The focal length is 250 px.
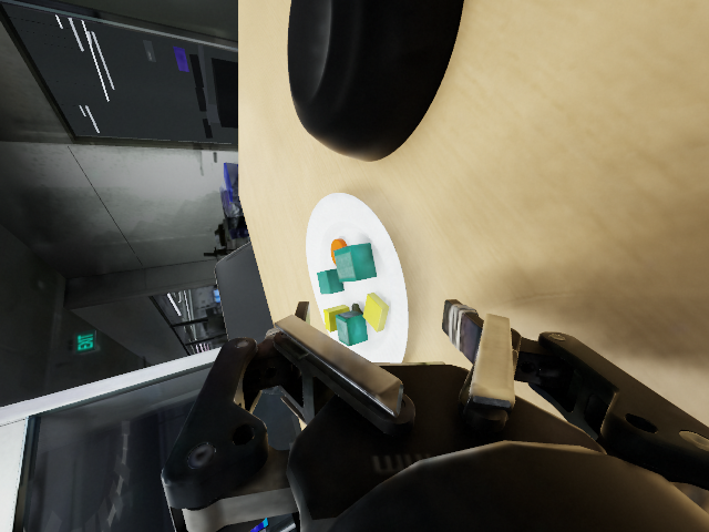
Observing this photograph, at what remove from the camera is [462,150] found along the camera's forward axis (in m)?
0.171

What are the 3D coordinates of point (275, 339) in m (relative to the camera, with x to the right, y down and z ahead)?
(-0.036, 0.033, 0.106)

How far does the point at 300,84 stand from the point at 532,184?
0.194m

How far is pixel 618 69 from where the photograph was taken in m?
0.111

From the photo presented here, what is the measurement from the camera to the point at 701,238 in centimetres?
10.2

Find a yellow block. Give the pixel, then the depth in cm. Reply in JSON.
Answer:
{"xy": [373, 308], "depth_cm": 26.6}

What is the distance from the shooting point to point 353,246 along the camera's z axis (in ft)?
0.844

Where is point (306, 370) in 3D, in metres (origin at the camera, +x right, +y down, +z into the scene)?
(-0.019, 0.039, 0.091)

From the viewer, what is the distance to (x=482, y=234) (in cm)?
16.9

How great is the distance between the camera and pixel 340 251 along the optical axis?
0.272 m

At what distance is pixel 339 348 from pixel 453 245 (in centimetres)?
13.3

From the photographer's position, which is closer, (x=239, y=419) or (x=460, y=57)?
(x=239, y=419)

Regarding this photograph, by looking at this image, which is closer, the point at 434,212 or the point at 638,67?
the point at 638,67

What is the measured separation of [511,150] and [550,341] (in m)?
0.102

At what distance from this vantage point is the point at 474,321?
134 mm

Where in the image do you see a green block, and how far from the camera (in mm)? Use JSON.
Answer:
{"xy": [351, 264], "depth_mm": 256}

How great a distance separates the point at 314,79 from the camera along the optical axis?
7.47 inches

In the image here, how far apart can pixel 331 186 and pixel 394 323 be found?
0.641ft

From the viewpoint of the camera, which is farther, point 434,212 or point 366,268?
point 366,268
